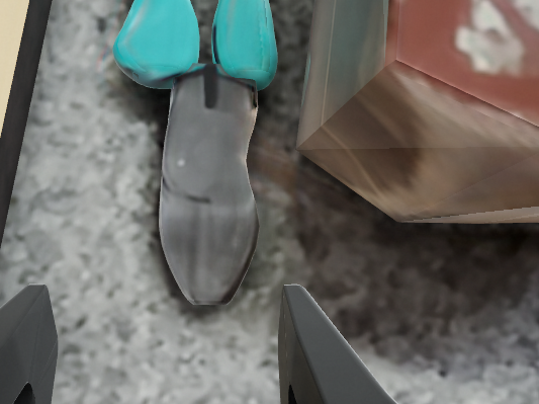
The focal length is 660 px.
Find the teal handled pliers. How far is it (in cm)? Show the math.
Position in the image: (210, 97)
Endpoints: (195, 16), (195, 304)
Size in the image = 304 − 16 = 288 px
Real size ≈ 6.2 cm
Distance from the camera = focal length × real size ÷ size in the image = 660 × 6.2 ÷ 288 = 14.2 cm
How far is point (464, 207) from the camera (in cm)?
12.8
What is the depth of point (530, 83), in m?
0.091
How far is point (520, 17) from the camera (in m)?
0.092
